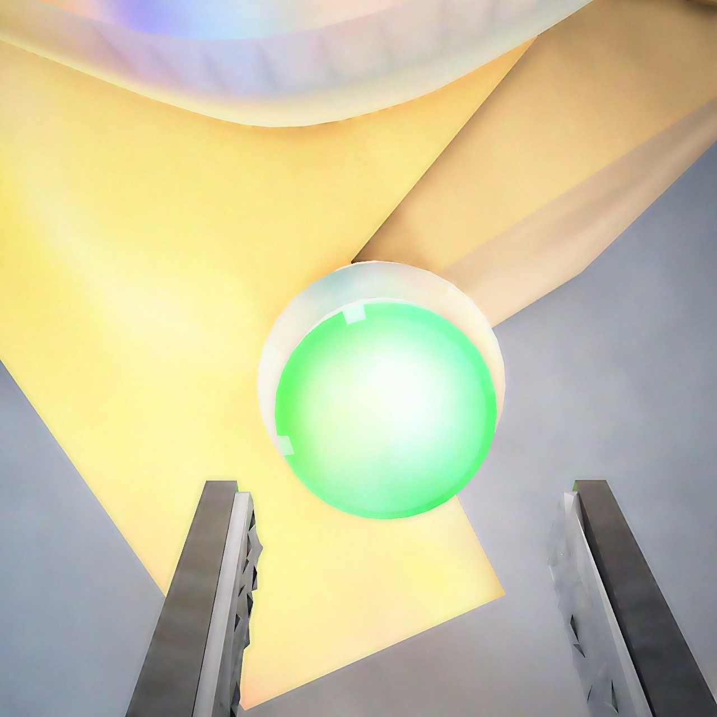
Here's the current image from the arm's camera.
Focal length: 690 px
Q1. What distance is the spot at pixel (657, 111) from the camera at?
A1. 10.6 in

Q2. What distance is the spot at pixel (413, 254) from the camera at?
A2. 11.0 in

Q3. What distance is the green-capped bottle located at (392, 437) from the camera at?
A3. 6.1 in

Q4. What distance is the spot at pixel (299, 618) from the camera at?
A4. 11.8 in

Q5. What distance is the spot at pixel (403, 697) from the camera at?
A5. 37.6 in

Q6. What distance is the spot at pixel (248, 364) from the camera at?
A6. 10.9 in

